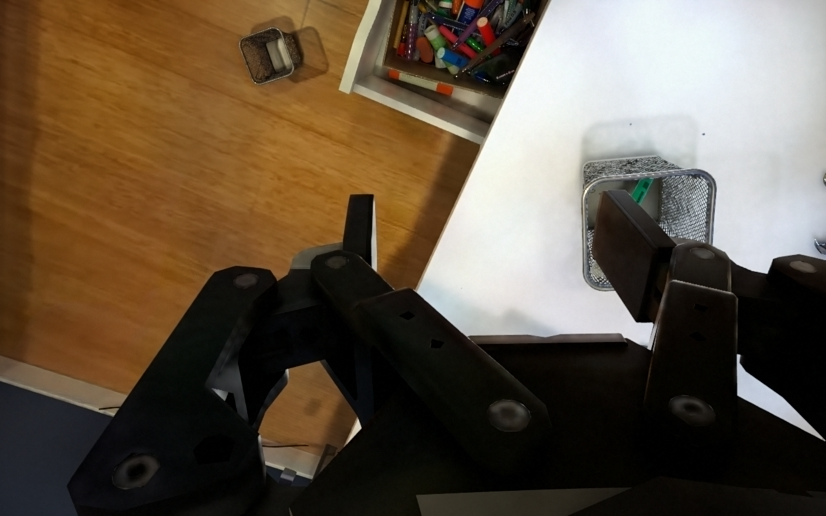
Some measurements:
Straight-line range from the fingertips to the grey mesh pen cup at [625, 175]: 0.30 m.
For the TCP to aim directly at the point at [568, 5], the required in-plane correction is 0.13 m to the right and 0.02 m up.
The distance separating the point at [644, 180] from the fingertips is 0.39 m.
